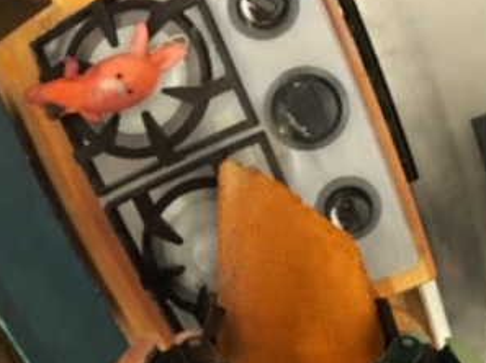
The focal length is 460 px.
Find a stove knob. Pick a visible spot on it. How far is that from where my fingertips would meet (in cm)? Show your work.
Where the fingertips would meet: at (301, 308), depth ≈ 22.1 cm
Stove knob: at (292, 108), depth ≈ 29.4 cm
Forward = object depth - fingertip depth = 29.4 - 22.1 = 7.3 cm
Right of the fingertips ≈ -0.6 cm
Down from the fingertips ≈ -12.0 cm
Straight-line distance = √(forward² + right² + down²) = √(7.3² + (-0.6)² + (-12.0)²) = 14.1 cm
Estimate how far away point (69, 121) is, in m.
0.31
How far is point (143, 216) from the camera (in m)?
0.32
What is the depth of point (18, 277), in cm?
23.7
